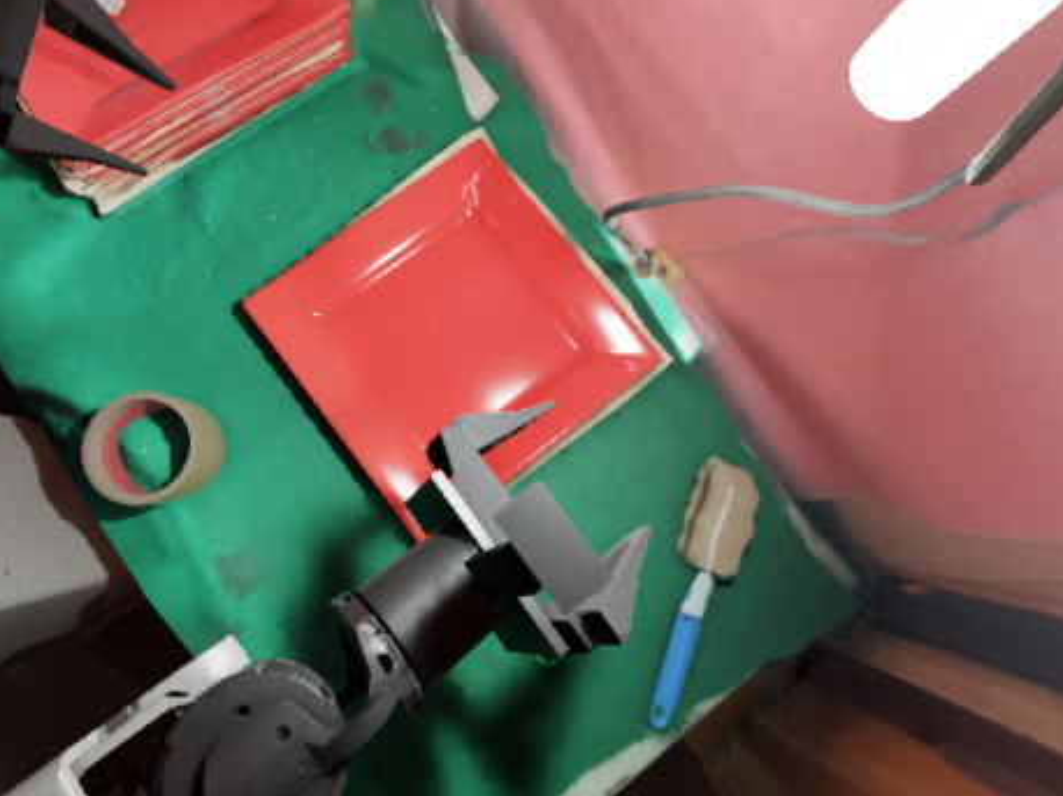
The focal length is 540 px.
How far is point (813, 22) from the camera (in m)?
0.278
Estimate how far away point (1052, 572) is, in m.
0.334
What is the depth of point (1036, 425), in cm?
29.1
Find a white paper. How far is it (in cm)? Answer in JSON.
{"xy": [481, 105], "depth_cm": 51.4}
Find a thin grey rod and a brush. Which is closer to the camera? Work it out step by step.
Thin grey rod: at (1015, 135), depth ≈ 12.2 cm
Brush: at (716, 502), depth ≈ 44.7 cm
Compare the depths: 12.2 < 44.7
Closer to the camera: thin grey rod
